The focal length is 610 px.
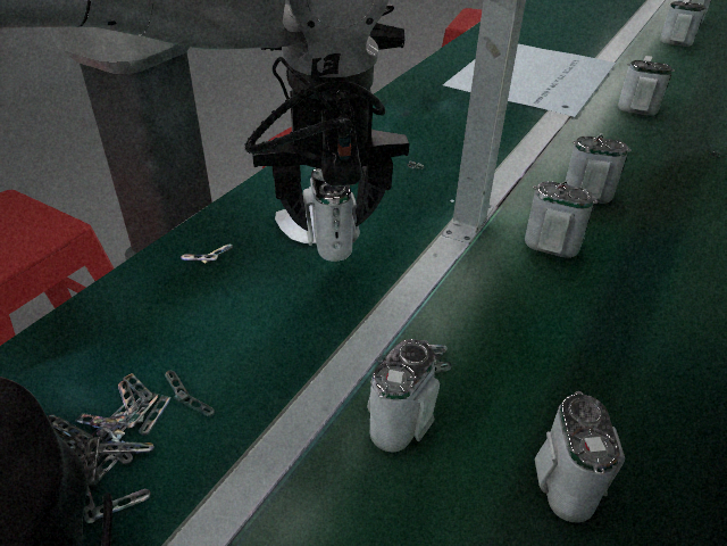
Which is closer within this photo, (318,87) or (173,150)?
(318,87)

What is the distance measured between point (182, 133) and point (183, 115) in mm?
24

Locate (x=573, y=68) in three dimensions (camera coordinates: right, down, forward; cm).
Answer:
(42.1, -40.9, 123.3)

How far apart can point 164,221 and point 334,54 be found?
46.7 centimetres

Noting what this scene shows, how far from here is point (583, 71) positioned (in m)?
1.223

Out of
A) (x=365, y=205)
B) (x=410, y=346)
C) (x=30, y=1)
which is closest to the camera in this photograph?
(x=30, y=1)

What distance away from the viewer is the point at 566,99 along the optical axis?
1116 mm

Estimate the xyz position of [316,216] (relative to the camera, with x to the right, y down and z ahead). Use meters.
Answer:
(-0.049, -0.058, 0.634)

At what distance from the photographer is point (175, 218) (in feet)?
2.849

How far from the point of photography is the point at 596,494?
0.465 metres

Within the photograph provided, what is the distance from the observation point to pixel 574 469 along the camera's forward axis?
455mm

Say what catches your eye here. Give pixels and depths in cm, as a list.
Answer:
- white paper (533, 83): 117.7 cm

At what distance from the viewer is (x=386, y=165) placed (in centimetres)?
59.2

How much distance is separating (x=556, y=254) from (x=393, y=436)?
0.357 m

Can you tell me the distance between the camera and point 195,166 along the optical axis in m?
0.867

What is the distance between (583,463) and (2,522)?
1.344ft

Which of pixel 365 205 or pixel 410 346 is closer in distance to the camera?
pixel 410 346

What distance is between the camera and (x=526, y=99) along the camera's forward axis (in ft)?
3.671
